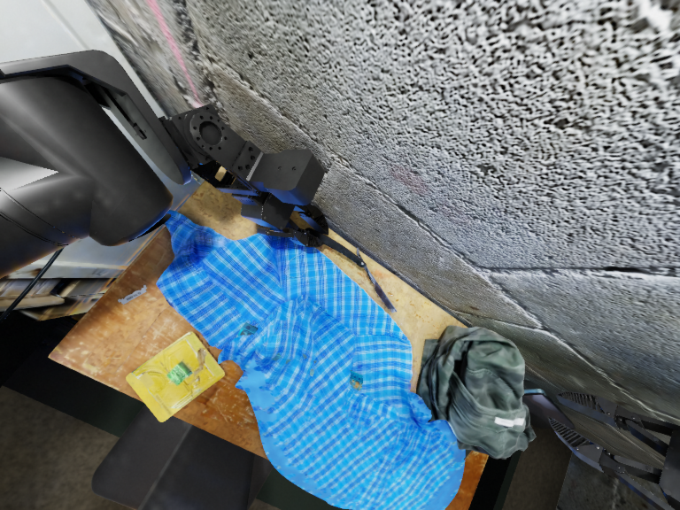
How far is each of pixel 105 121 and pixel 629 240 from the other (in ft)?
1.312

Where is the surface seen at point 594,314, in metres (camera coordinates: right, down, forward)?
(0.282, 0.066, 0.242)

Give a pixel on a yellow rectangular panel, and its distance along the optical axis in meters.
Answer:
(167,371), 0.375 meters

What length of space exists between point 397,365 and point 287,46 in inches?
21.10

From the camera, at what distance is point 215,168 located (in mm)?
297

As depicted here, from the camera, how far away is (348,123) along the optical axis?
0.669 feet

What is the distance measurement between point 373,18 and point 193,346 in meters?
0.480

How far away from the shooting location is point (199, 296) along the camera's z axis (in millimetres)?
366

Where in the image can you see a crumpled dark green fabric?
[478, 412]

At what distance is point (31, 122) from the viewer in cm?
14.1

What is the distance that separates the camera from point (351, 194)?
0.317 metres

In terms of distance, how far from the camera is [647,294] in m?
0.181

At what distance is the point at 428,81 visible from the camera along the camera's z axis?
0.135 meters

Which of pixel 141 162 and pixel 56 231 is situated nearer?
pixel 56 231

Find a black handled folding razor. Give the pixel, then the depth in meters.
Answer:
[338,246], 0.434 meters

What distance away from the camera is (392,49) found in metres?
0.132

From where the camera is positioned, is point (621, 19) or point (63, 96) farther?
point (63, 96)

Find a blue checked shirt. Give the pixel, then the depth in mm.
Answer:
(305,294), 432 mm

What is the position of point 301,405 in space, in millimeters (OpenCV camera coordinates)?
(-72, 280, 405)

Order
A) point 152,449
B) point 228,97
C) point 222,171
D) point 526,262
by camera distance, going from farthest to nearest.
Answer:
point 152,449, point 222,171, point 228,97, point 526,262

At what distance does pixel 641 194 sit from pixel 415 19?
0.526 feet
